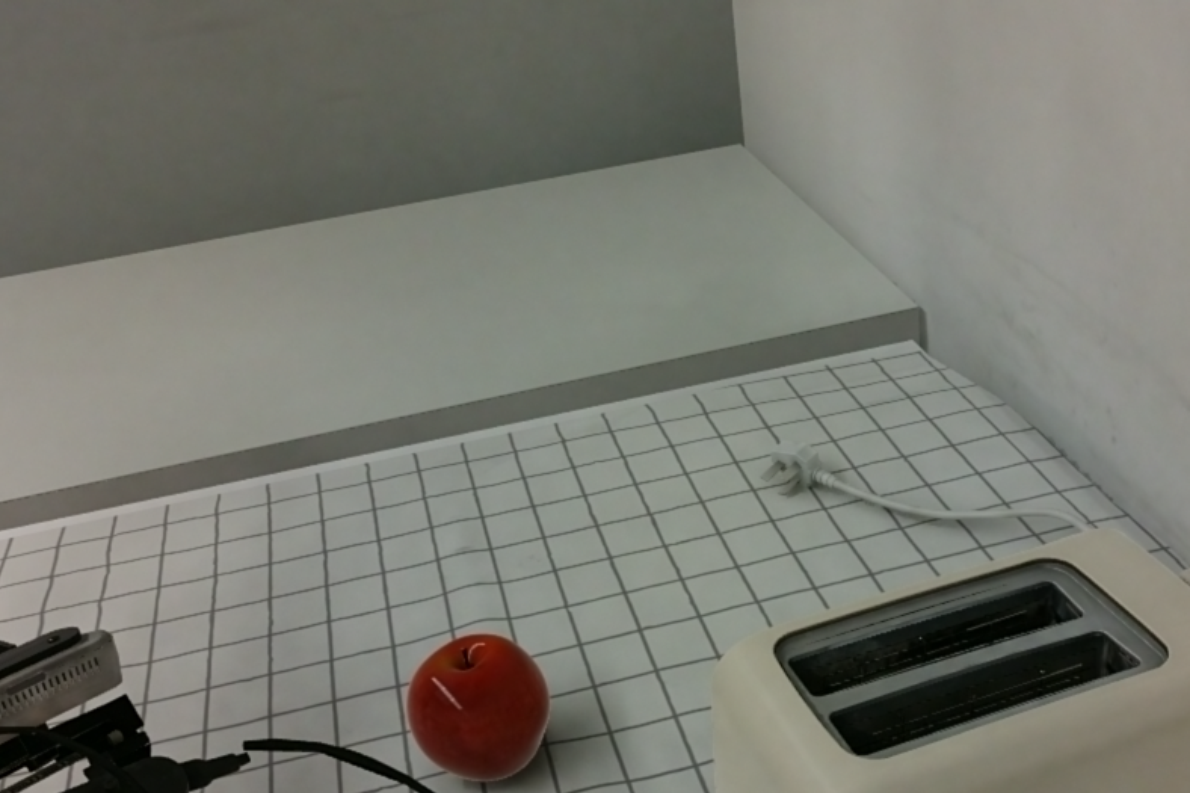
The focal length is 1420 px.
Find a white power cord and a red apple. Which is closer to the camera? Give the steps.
White power cord: at (799, 458), depth ≈ 102.8 cm
Red apple: at (467, 707), depth ≈ 76.2 cm
Compare the depths: 76.2 < 102.8
Closer to the camera: red apple
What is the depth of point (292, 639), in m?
0.949
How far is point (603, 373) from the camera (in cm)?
122.6
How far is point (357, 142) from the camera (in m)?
1.642
